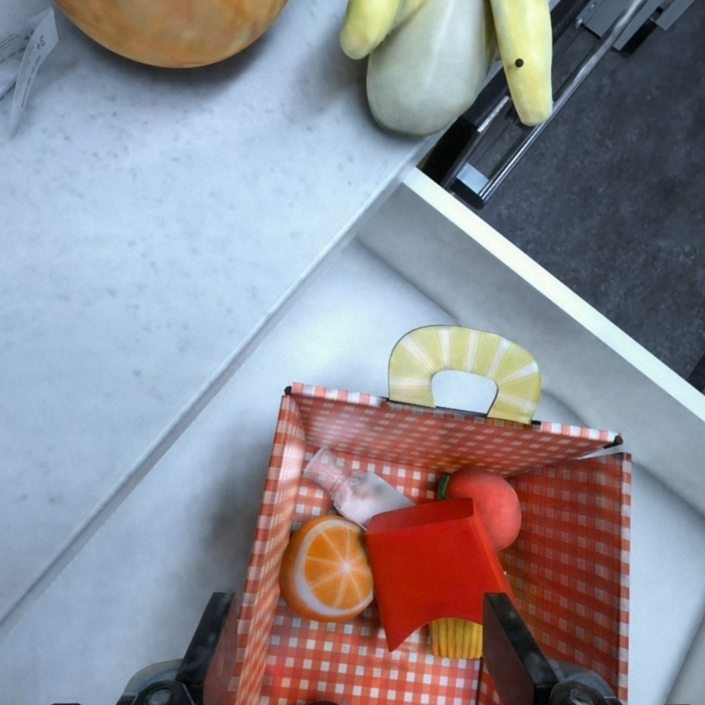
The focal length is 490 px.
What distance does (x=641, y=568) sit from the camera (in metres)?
0.35

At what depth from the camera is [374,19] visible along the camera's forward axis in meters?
0.16

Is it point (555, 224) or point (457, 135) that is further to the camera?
point (555, 224)

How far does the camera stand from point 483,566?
9.96 inches

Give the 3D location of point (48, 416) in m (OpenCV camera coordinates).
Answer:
(-0.098, 0.021, 0.153)

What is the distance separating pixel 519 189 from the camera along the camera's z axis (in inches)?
49.72

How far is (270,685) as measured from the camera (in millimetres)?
283

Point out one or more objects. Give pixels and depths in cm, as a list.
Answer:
- small plastic bottle (334, 478): 29.2 cm
- yellow banana toy (400, 15): 16.7 cm

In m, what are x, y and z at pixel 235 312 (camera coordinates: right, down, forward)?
(-0.042, -0.014, 0.171)

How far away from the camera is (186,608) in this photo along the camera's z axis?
29.2 cm

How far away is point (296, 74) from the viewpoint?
0.20m

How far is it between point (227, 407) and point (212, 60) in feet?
0.69

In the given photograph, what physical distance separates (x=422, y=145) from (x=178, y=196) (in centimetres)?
10.1

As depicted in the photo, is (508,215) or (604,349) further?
(508,215)

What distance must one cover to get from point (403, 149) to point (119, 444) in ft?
0.51

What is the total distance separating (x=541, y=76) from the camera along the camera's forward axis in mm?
166

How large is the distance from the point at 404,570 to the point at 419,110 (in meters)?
0.22

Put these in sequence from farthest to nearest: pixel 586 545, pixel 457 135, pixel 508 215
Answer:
pixel 508 215 → pixel 457 135 → pixel 586 545
